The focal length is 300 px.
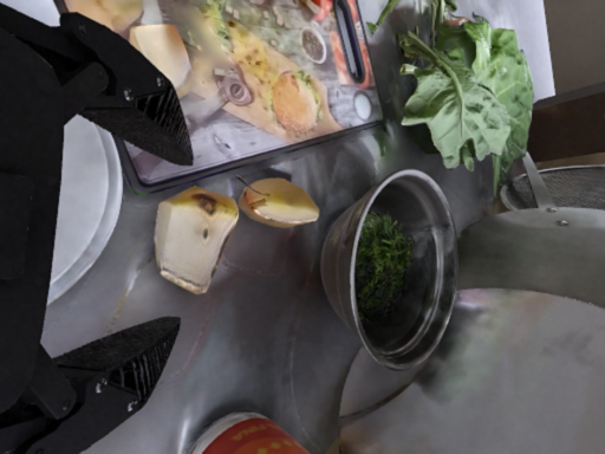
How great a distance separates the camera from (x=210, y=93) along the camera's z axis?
0.784ft

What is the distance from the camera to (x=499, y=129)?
341 mm

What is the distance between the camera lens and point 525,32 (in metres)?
0.832

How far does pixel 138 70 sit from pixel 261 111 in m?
0.157

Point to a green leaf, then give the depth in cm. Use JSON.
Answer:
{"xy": [459, 98], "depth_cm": 32.6}

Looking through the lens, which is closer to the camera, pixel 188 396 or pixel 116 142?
pixel 116 142

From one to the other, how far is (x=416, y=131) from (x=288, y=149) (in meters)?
0.236

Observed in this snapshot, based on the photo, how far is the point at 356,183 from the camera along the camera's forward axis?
1.185 feet

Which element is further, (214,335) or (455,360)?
(455,360)

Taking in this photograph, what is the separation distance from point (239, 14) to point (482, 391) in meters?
0.407

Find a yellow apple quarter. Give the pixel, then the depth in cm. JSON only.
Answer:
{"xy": [296, 207], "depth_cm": 25.3}

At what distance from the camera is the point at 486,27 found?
0.389 metres

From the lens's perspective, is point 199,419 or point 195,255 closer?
point 195,255

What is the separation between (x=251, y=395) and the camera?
0.866 feet

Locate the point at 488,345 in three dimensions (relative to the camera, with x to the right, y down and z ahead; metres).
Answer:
(0.202, 0.129, 0.328)

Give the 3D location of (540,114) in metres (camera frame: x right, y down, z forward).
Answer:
(0.589, -0.279, 0.746)

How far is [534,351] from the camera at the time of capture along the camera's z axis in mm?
313

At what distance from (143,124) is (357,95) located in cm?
28.2

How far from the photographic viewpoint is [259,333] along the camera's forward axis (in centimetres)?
27.1
